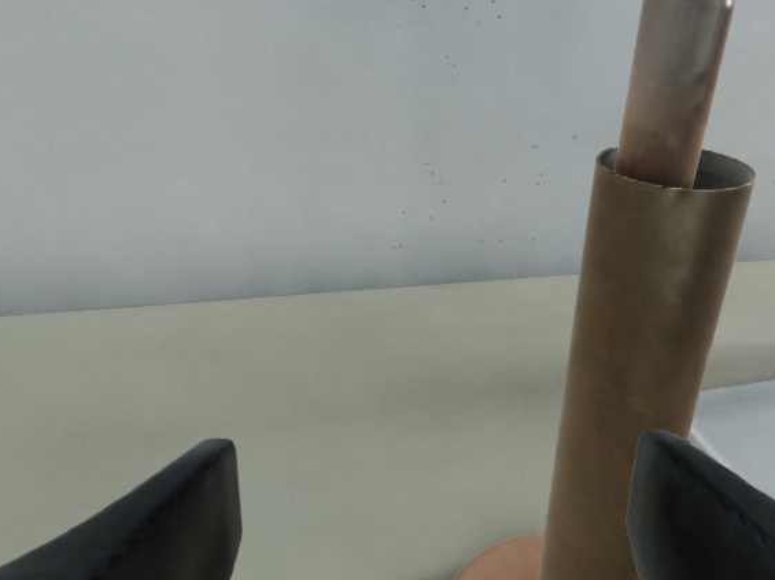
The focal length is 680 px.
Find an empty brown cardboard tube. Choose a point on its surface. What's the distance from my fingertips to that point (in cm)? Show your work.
Where the fingertips would meet: pixel (442, 481), depth ≈ 12.3 cm
Empty brown cardboard tube: pixel (638, 354), depth ≈ 22.6 cm
Forward = object depth - fingertip depth = 22.6 - 12.3 = 10.3 cm
Right of the fingertips ≈ 6.2 cm
Down from the fingertips ≈ -1.6 cm
Distance = √(forward² + right² + down²) = √(10.3² + 6.2² + (-1.6)²) = 12.1 cm
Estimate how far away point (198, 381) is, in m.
0.545
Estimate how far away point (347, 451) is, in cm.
48.3
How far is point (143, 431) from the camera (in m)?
0.490
